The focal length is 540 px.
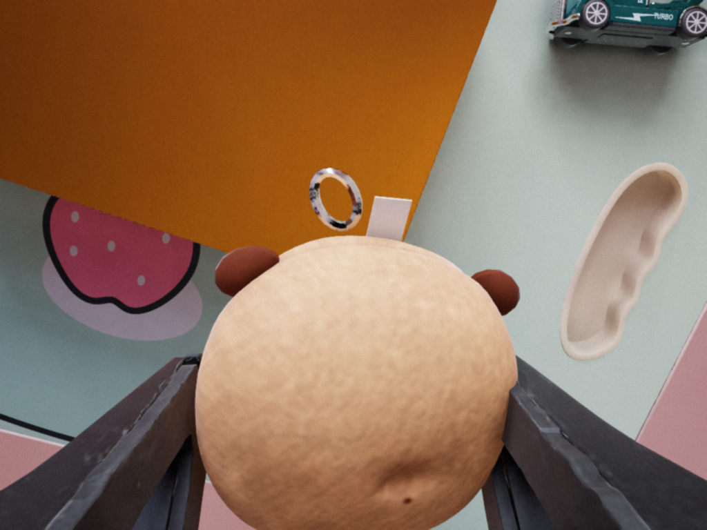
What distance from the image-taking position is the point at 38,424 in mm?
305

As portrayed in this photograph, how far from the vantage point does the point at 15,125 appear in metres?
0.193

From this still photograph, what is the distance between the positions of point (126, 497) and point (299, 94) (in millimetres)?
155

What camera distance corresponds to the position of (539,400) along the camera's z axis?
7.5 centimetres

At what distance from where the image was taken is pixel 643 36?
23.4cm

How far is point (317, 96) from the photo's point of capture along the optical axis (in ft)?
0.627

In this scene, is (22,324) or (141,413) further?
(22,324)

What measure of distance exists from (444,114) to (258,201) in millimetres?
74

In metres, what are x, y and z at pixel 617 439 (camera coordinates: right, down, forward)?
(0.031, 0.021, 0.064)

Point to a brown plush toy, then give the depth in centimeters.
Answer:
[294,432], 7.1 centimeters

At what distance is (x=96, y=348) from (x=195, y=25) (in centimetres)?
18.8

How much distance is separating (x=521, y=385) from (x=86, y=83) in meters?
0.180

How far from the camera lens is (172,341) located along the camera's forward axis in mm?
292

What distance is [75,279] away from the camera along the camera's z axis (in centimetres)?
28.2

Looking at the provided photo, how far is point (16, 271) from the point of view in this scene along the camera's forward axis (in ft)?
0.920

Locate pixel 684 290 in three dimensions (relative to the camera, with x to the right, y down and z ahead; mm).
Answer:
(175, 13, 286)

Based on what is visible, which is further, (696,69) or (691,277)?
(691,277)

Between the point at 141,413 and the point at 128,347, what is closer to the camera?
the point at 141,413
